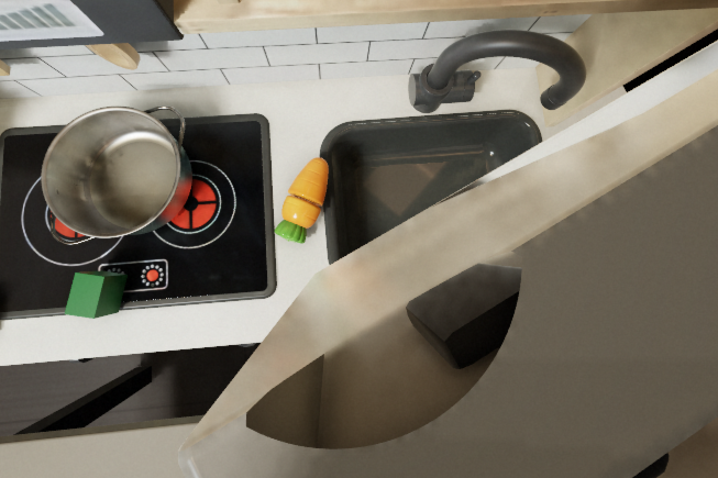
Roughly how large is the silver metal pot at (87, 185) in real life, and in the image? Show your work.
Real span ≈ 12.1 cm
Edge pixels: (105, 106), (126, 235)
Span in pixels = sqrt((126 - 105)^2 + (235 - 106)^2) = 131 px
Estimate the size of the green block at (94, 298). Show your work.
Real span ≈ 4.5 cm
Edge pixels: (92, 318), (99, 270)
Span in pixels = sqrt((99 - 92)^2 + (318 - 270)^2) = 49 px
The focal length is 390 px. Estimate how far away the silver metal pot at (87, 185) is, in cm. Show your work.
Distance = focal length * real span / span in pixels = 390 * 12.1 / 131 = 36.0 cm
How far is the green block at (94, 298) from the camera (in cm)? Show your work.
Distance = focal length * real span / span in pixels = 390 * 4.5 / 49 = 35.8 cm
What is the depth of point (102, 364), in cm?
88.2
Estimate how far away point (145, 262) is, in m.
0.383
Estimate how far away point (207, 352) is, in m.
0.896
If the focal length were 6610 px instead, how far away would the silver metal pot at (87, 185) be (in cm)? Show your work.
Distance = focal length * real span / span in pixels = 6610 * 12.1 / 131 = 610.5 cm
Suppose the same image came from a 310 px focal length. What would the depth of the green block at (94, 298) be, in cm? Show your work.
Distance = focal length * real span / span in pixels = 310 * 4.5 / 49 = 28.5 cm
